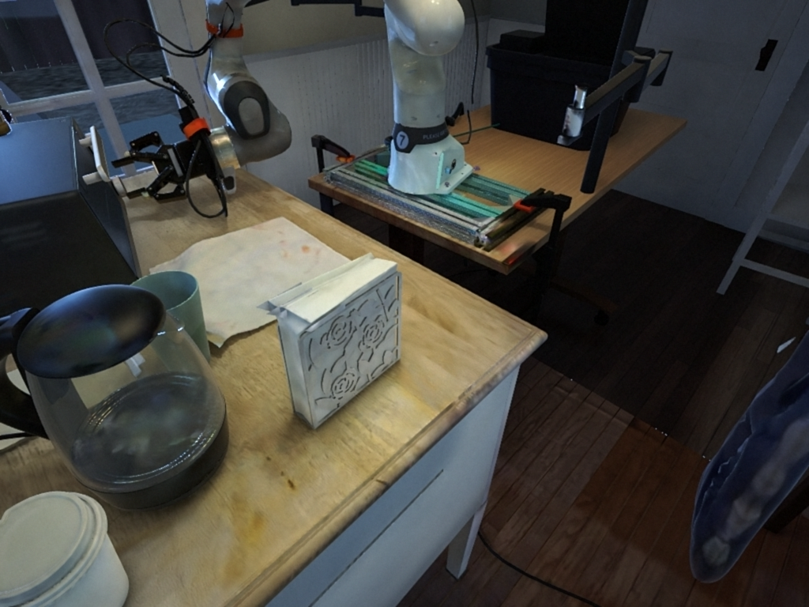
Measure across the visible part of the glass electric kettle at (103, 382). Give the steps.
True size ~ 22.2 cm
Endpoints: (74, 292), (144, 508)
Size in the image = sqrt((144 - 74)**2 + (508 - 292)**2) = 227 px
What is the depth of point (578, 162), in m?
1.32
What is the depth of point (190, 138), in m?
0.88
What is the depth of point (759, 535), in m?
1.36
